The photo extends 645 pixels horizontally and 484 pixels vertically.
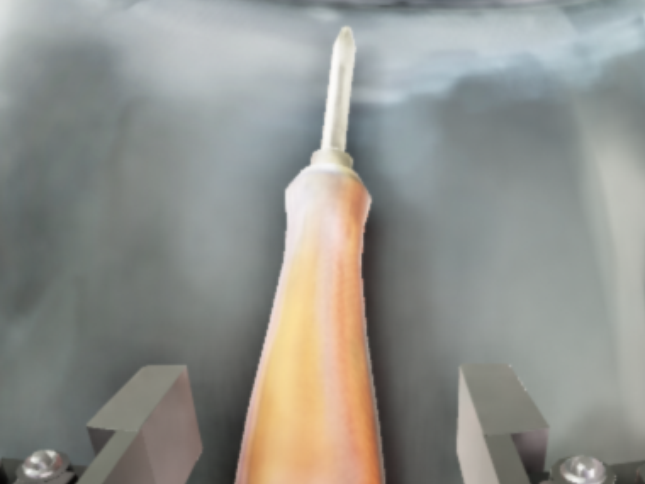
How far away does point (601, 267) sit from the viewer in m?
0.100

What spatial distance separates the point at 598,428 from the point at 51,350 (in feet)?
0.337

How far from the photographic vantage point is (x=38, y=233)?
0.105m

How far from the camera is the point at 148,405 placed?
66mm

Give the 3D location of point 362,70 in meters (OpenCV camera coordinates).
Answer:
(0.009, -0.044, 0.134)

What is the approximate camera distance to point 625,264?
97mm

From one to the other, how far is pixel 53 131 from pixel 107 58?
0.028m

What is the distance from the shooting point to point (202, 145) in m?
0.125

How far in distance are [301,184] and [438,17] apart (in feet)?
0.234

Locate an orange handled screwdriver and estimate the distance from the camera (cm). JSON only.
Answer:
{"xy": [299, 462], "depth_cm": 7.6}

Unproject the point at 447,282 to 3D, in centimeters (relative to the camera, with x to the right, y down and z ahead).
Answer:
(2.5, 0.8, 10.8)

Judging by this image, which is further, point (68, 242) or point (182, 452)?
point (68, 242)

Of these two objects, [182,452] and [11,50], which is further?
[11,50]

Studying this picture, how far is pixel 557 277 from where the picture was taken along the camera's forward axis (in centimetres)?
10.3

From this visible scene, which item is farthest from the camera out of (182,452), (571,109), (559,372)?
(571,109)

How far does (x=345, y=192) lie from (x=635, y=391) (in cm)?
6.6

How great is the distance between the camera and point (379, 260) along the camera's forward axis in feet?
0.368

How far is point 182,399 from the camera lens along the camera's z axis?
75mm
